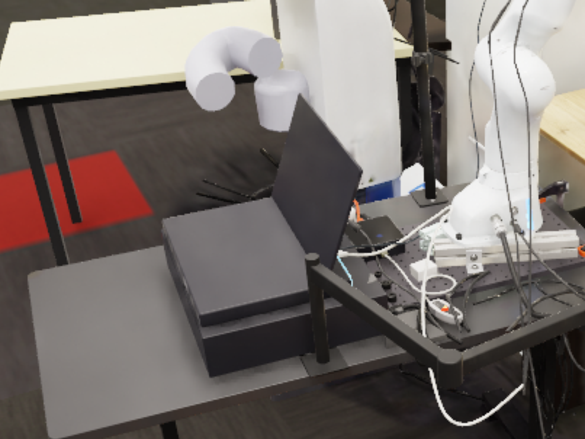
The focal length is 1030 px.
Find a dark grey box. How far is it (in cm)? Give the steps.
Location: (214, 265)
Edge pixels: (194, 309), (355, 160)
Span in the image = √((355 − 194)² + (309 − 160)²) = 219 px
Physical span ≈ 40.0 cm
Distance = focal length × physical span / span in the image = 1030 × 40.0 / 219 = 188.1 cm
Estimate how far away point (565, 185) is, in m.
2.42
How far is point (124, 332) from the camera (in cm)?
205.1
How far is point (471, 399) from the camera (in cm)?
304.7
